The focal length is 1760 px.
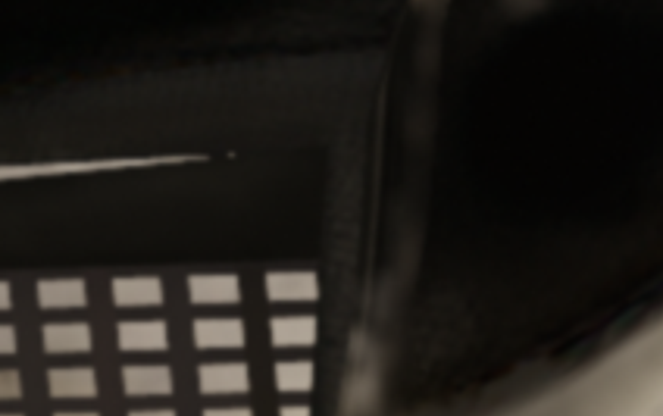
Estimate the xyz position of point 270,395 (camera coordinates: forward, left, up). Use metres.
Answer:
(0.169, 0.006, -0.018)

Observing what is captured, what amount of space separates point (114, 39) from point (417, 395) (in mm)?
51

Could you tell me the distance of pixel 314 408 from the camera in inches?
5.43

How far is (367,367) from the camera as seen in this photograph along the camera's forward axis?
4.82 inches

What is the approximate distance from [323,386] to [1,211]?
0.131 ft

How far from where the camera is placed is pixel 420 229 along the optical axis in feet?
0.39

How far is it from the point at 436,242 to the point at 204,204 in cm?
4.5

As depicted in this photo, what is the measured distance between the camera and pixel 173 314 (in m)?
0.17

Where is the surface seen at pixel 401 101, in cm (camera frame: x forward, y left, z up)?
(12.7, -0.5, 0.8)

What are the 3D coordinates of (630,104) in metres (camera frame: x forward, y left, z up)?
(0.116, -0.020, 0.007)

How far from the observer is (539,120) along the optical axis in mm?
118

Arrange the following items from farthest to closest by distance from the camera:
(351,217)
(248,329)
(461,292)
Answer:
(248,329), (351,217), (461,292)

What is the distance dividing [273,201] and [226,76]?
13 mm

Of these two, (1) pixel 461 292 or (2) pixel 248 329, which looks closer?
(1) pixel 461 292

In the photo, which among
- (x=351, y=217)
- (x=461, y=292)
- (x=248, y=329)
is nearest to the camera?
(x=461, y=292)

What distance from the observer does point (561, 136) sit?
0.383 feet

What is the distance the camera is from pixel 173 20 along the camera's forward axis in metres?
0.15

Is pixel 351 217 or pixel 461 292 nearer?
pixel 461 292

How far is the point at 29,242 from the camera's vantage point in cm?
16.9

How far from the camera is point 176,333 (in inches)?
6.75
